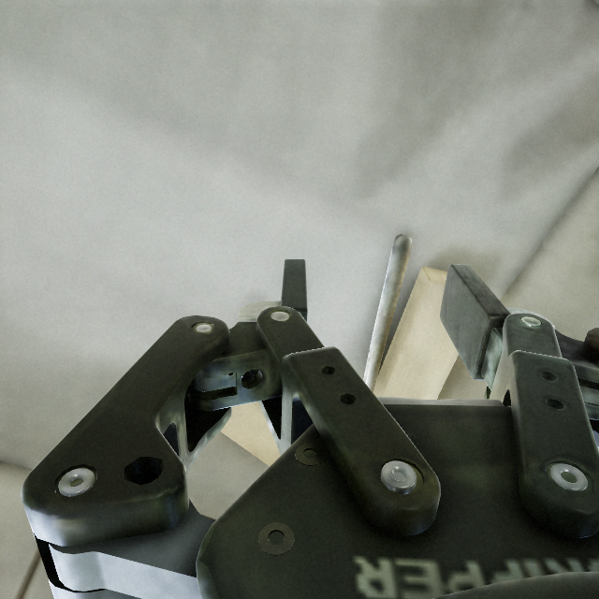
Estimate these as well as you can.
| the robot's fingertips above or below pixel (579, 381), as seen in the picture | Above. |
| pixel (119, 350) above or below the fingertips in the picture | Below. |
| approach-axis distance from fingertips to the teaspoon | 35 millimeters. |
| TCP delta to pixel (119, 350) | Left by 109 millimeters; down by 52 millimeters; forward by 39 millimeters. |
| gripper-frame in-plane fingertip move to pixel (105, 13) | Left by 90 millimeters; up by 83 millimeters. |
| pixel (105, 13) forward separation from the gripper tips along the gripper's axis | 36 millimeters. |
